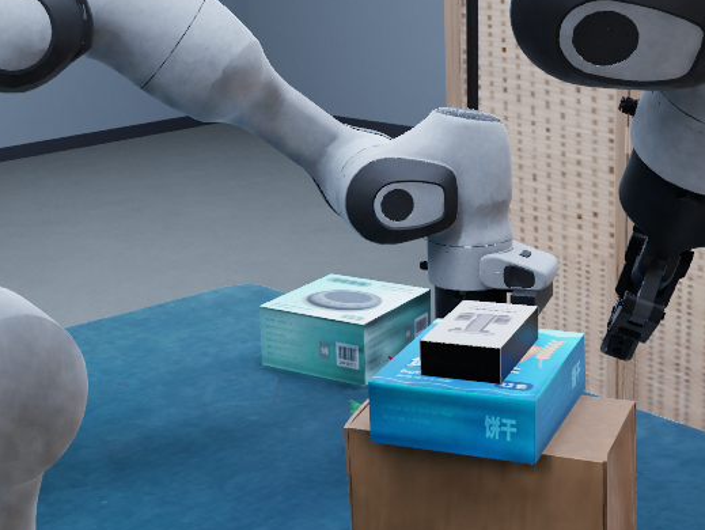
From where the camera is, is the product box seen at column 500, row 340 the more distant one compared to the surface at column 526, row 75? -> no
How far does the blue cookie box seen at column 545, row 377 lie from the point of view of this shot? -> From where the picture was taken, the blue cookie box seen at column 545, row 377 is about 982 mm away.
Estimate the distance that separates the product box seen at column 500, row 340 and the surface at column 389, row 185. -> Between the product box seen at column 500, row 340 and the surface at column 389, row 185, the distance is 263 mm.
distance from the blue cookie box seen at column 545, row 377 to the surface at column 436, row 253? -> Between the blue cookie box seen at column 545, row 377 and the surface at column 436, row 253, the distance is 298 mm.
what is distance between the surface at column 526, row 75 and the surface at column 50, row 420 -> Measured point to point, the surface at column 526, row 75 and the surface at column 50, row 420 are 1797 mm apart.
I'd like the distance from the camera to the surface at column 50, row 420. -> Along the camera's viewing axis, the surface at column 50, row 420 is 630 mm out.
